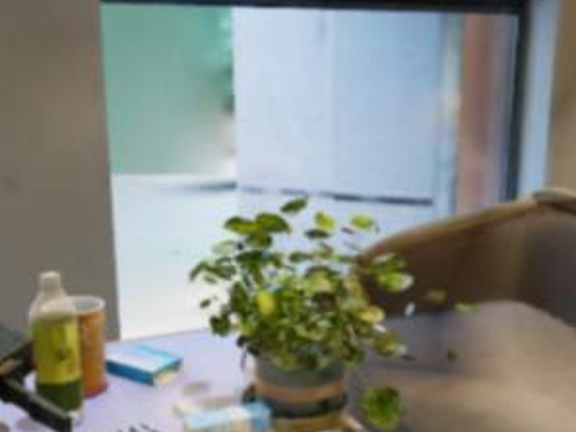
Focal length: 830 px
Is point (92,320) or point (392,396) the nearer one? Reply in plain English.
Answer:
I'd say point (392,396).
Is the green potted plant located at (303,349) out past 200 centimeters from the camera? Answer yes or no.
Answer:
no
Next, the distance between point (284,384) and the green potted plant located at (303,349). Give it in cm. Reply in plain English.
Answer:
About 5.4 centimeters.
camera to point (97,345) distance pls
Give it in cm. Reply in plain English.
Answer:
Depth: 123.0 centimeters.
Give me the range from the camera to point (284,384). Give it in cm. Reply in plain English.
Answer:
Close to 111.6 centimeters.
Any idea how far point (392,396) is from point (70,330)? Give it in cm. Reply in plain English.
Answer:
It comes to 43.8 centimeters.
